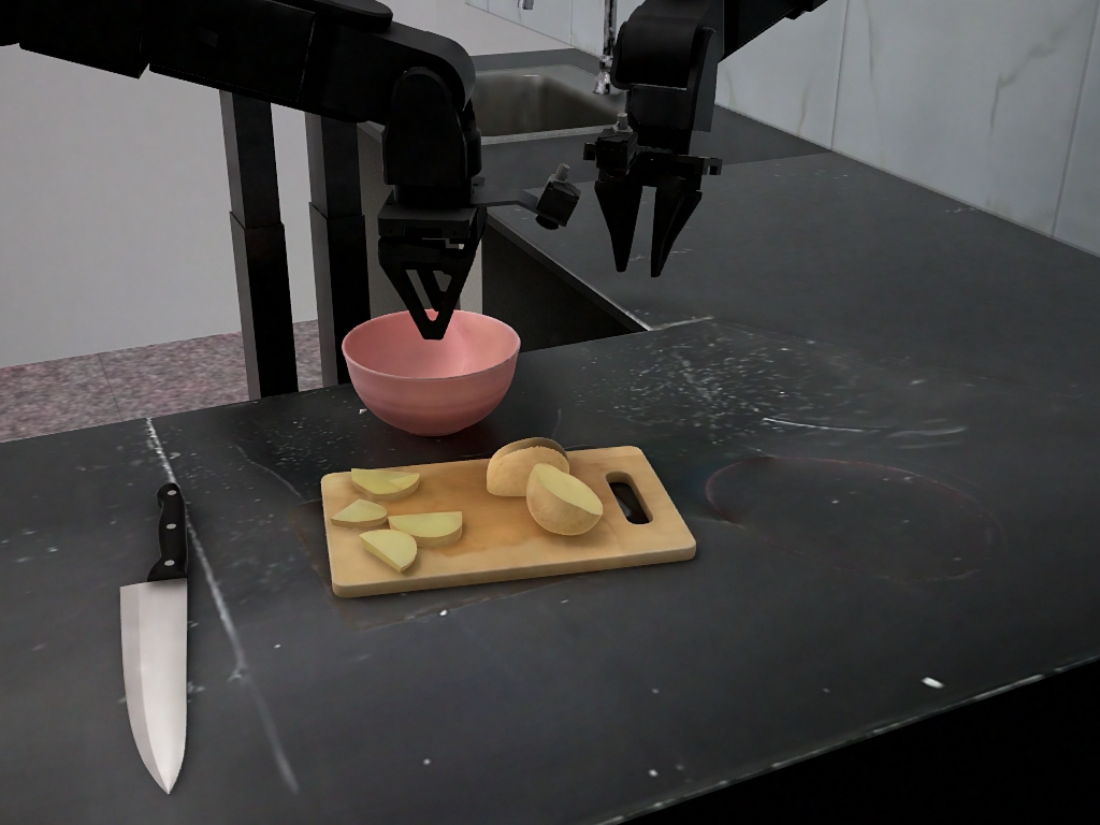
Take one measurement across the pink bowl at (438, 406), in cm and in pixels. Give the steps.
Physical span ≈ 13.6 cm
Opposite edges: (349, 373), (514, 373)
Span in pixels = 514 − 349 = 165 px
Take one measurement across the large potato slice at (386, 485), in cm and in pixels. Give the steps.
Physical span ≈ 4.9 cm
Opposite edges: (353, 483), (416, 488)
Span in pixels = √((416 − 353)² + (488 − 483)²) = 63 px
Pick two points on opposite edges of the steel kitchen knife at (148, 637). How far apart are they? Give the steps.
Physical span ≈ 4.2 cm
Opposite edges: (121, 637), (186, 638)
Span in pixels = √((186 − 121)² + (638 − 637)²) = 65 px
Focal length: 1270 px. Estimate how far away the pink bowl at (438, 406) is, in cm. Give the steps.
Distance = focal length × physical span / span in pixels = 1270 × 13.6 / 165 = 104.7 cm
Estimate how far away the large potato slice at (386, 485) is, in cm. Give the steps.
Distance = focal length × physical span / span in pixels = 1270 × 4.9 / 63 = 98.8 cm
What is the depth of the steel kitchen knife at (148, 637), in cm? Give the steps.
Distance = focal length × physical span / span in pixels = 1270 × 4.2 / 65 = 82.1 cm
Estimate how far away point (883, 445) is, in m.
1.076
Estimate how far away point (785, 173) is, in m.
1.824
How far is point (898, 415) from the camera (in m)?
1.127
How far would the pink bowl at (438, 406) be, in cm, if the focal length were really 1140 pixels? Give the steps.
Distance = focal length × physical span / span in pixels = 1140 × 13.6 / 165 = 94.0 cm
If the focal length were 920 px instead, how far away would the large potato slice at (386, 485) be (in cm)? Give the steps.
Distance = focal length × physical span / span in pixels = 920 × 4.9 / 63 = 71.6 cm
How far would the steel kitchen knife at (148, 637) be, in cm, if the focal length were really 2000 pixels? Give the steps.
Distance = focal length × physical span / span in pixels = 2000 × 4.2 / 65 = 129.2 cm
